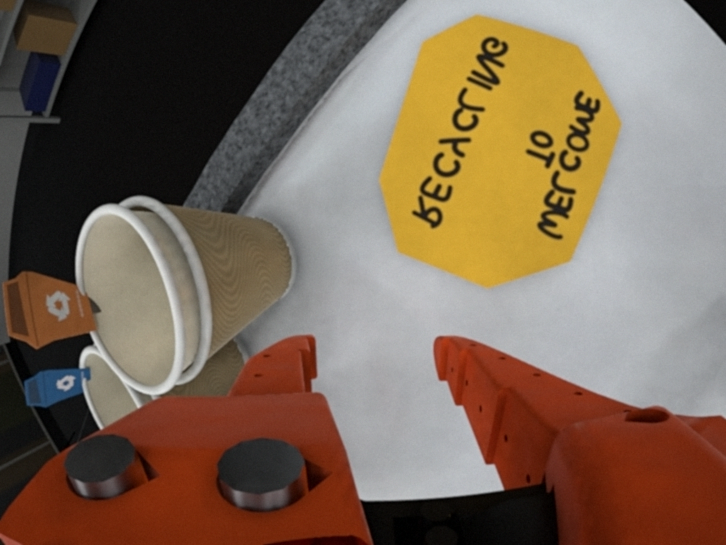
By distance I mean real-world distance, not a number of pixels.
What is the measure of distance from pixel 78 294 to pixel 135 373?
0.05 m

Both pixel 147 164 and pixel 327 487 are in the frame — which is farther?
pixel 147 164

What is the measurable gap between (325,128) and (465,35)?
0.09 metres

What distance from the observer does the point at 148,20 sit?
1131 millimetres

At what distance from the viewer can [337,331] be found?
207mm

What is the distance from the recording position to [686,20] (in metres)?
0.10

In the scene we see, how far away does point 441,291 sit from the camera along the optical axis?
0.18m

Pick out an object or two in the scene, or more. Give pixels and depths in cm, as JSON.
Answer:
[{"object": "yellow welcome sign", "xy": [490, 149], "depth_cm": 15.5}, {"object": "beige paper cup", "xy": [242, 266], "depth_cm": 15.1}]

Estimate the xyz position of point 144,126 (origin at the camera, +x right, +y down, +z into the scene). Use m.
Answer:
(-0.898, -0.598, 1.221)

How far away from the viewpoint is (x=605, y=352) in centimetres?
15.3

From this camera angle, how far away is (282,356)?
71 mm

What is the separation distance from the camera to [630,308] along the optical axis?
14.4cm

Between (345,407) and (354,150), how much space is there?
152mm

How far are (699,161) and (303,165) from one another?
211 mm

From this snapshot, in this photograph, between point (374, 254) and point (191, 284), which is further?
point (374, 254)

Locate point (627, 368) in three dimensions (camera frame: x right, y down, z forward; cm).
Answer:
(13.7, 5.0, 14.9)

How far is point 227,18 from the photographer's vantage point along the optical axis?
98.7 cm
